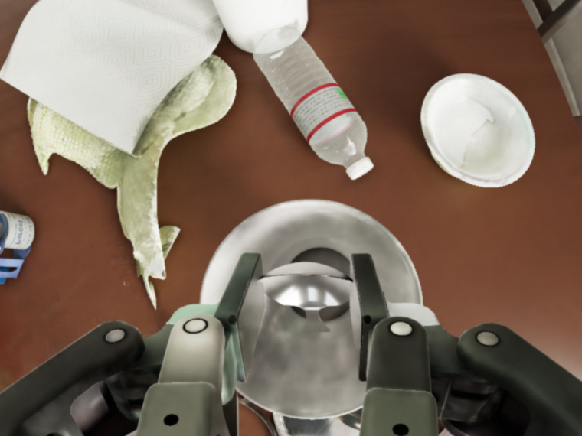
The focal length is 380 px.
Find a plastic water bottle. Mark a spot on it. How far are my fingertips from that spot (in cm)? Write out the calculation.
Where the fingertips would meet: at (307, 279), depth ≈ 12.4 cm
Plastic water bottle: at (333, 108), depth ≈ 37.5 cm
Forward = object depth − fingertip depth = 37.5 − 12.4 = 25.1 cm
Right of the fingertips ≈ 1.3 cm
Down from the fingertips ≈ -13.8 cm
Straight-line distance = √(forward² + right² + down²) = √(25.1² + 1.3² + (-13.8)²) = 28.7 cm
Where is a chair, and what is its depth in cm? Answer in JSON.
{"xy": [571, 5], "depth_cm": 54.7}
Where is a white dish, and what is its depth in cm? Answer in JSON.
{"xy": [495, 122], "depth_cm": 40.9}
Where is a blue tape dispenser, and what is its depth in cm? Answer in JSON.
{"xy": [14, 237], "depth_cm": 38.4}
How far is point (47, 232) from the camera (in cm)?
42.6
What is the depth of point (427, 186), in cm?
42.8
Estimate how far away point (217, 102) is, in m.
0.421
